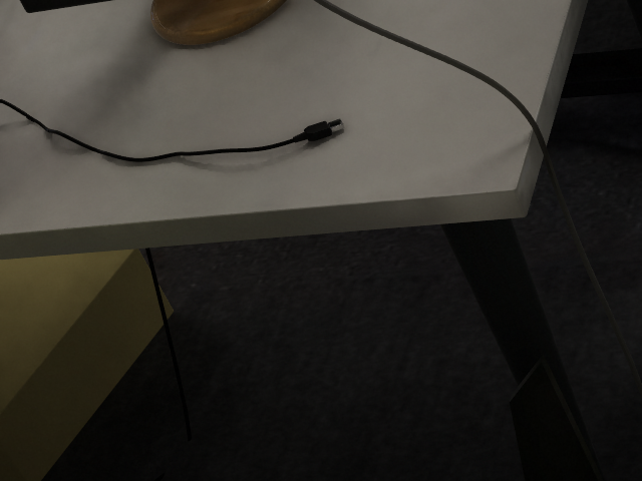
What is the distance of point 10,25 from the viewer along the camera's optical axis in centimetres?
216.5

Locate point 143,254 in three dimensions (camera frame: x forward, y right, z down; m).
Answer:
(3.036, -0.270, 0.021)

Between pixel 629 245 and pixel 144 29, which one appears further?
pixel 629 245

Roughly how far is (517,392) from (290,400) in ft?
2.796

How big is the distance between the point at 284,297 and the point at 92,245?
1008mm

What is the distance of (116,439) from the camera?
9.004 feet

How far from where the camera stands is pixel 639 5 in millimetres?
2324

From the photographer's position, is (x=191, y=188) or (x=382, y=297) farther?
(x=382, y=297)

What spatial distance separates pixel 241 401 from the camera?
2710 millimetres

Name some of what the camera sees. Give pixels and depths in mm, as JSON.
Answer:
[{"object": "black cable", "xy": [318, 130], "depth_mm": 1797}]

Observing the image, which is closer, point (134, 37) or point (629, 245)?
point (134, 37)

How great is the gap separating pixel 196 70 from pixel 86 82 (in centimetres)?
12.8

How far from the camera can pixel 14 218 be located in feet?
6.189

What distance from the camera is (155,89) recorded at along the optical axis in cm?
196.4

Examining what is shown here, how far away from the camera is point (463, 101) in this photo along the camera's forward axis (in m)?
1.767

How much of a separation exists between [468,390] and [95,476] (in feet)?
1.742

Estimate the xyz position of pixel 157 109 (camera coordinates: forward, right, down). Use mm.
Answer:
(1936, -159, -127)

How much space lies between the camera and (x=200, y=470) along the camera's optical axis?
263.9 centimetres
